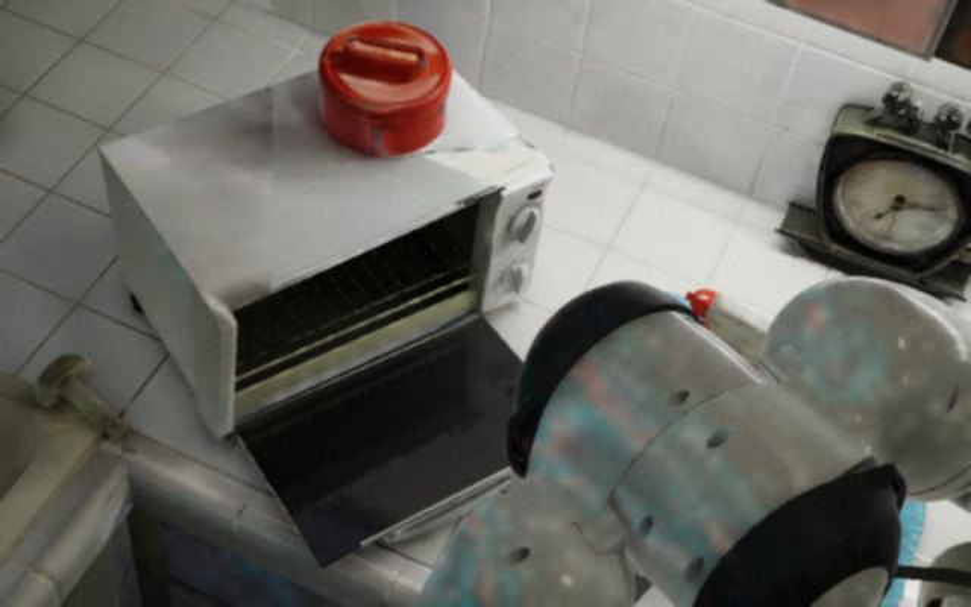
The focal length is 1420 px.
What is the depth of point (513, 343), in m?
1.424
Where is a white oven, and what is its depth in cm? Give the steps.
Pixel: (223, 220)
Opposite edges: (286, 79), (445, 523)
Size in the image = √((445 - 286)² + (523 - 79)²) = 472 px
True size ≈ 43.9 cm
Depth = focal length × true size / size in the image = 1420 × 43.9 / 472 = 132.1 cm
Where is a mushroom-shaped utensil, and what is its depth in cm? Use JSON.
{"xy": [50, 389], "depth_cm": 127.6}
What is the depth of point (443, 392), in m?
1.339
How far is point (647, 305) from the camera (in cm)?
70.9
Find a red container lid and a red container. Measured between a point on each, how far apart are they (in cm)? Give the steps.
Red container lid: at (398, 58), depth ≈ 126.4 cm
Red container: at (428, 117), depth ≈ 127.9 cm
Difference across the image ≈ 5.7 cm
Depth difference = 127.9 - 126.4 = 1.5 cm
Straight-line distance = √(difference across the image² + depth difference²) = √(5.7² + 1.5²) = 5.9 cm
